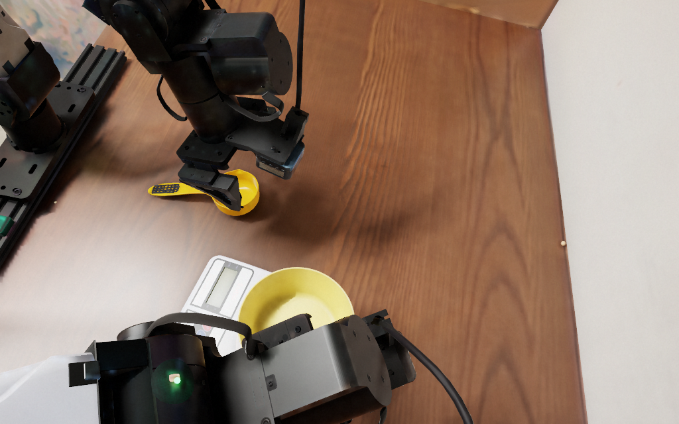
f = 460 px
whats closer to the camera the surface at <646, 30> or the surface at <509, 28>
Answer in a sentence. Of the surface at <646, 30> and the surface at <509, 28>, nearest the camera position is the surface at <646, 30>.
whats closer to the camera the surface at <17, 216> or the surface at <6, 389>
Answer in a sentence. Of the surface at <17, 216> and the surface at <6, 389>, nearest the camera position is the surface at <6, 389>.
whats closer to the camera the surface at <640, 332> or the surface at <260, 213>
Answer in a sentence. Of the surface at <640, 332> and the surface at <260, 213>, nearest the camera position is the surface at <640, 332>.
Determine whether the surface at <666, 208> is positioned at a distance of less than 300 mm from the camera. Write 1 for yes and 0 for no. 0
